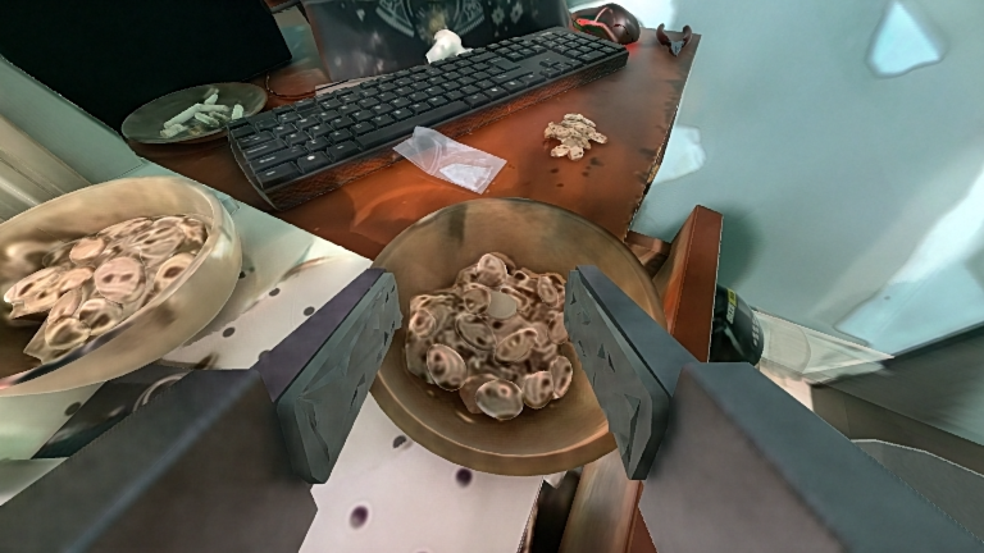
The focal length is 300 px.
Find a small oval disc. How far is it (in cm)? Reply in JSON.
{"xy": [560, 368], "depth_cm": 10.8}
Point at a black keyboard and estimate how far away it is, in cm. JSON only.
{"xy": [495, 83], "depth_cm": 30.7}
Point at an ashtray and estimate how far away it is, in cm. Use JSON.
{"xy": [245, 96], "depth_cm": 32.0}
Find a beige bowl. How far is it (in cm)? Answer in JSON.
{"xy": [154, 197], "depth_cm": 14.5}
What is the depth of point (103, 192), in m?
0.137
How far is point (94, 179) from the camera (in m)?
0.191
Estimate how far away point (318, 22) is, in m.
0.309
